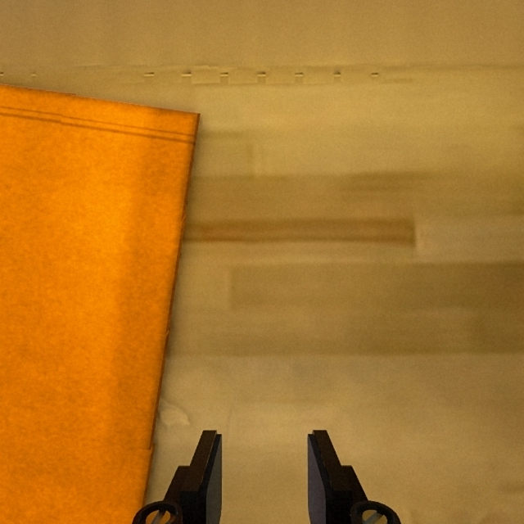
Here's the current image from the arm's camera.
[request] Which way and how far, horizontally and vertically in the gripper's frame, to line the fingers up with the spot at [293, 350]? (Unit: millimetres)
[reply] Move 18 millimetres right and 29 millimetres up.
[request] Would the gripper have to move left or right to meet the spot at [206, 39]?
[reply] Left.
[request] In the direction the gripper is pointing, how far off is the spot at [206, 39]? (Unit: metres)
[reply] 0.069 metres in the pointing direction.
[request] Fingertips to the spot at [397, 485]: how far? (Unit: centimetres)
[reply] Something like 12.5 centimetres.
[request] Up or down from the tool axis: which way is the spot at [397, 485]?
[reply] For pointing at the spot at [397, 485], the required vertical shift in gripper coordinates is down.
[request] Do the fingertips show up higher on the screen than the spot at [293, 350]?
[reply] No.
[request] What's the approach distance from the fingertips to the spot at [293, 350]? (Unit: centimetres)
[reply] 7.5 centimetres forward.
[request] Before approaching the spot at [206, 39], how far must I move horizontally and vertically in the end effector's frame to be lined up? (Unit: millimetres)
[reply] It's 35 millimetres left and 221 millimetres up in the gripper's frame.
